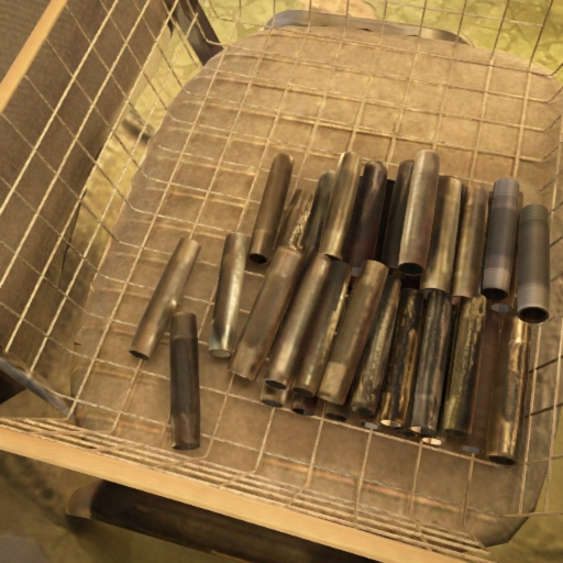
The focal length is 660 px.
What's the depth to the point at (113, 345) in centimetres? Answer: 53.5
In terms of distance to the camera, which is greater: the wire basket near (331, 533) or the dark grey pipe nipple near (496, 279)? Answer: dark grey pipe nipple
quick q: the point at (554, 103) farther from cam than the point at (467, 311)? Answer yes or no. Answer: Yes
